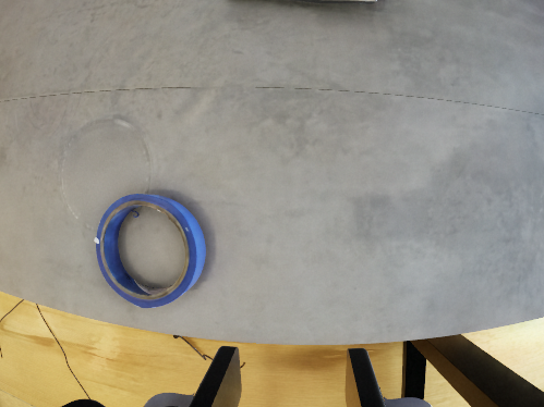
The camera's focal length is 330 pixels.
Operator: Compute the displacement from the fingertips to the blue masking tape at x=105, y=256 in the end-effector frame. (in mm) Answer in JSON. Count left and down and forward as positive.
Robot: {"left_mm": 163, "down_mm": -2, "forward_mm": 134}
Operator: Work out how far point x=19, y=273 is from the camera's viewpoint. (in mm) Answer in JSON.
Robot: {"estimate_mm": 245}
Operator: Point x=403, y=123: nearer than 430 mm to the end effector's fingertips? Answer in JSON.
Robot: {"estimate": true}
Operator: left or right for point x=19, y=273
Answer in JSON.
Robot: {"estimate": "left"}
